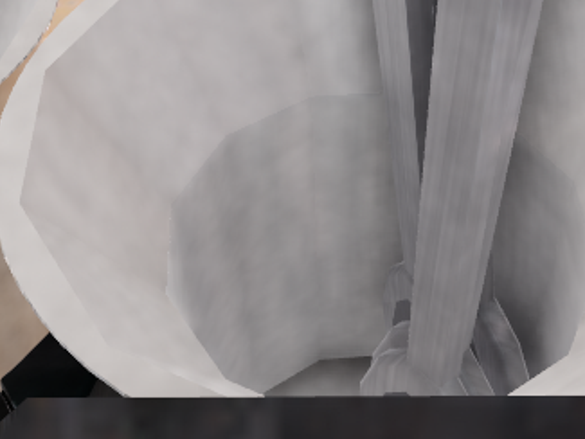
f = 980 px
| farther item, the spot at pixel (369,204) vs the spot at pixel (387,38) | The spot at pixel (369,204) |
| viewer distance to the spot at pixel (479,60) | 10.4 cm |
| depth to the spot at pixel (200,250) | 13.4 cm |
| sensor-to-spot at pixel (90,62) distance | 11.3 cm |
